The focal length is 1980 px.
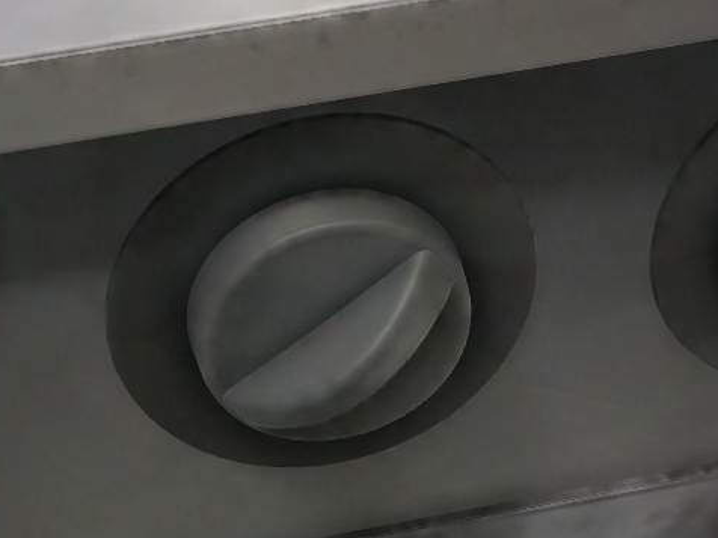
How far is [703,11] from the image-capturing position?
0.795 ft

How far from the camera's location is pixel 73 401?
0.874 ft

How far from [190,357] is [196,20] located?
53mm

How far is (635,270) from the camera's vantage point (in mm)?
274

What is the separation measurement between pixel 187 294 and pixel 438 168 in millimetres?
37

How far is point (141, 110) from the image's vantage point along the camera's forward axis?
23.3cm

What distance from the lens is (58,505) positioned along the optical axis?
277 mm

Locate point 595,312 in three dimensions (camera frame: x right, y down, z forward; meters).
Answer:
(0.033, 0.006, 0.277)

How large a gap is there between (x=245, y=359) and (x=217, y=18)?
1.90 inches

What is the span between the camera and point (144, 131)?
243mm

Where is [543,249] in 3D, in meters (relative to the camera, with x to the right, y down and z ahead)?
(0.025, -0.003, 0.268)

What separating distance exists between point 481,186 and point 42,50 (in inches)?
2.45

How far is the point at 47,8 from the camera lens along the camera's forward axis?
0.772 ft

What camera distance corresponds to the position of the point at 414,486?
289 millimetres

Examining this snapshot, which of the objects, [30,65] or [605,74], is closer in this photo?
[30,65]

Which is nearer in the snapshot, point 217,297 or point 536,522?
point 217,297

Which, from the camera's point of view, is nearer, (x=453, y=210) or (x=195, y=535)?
(x=453, y=210)
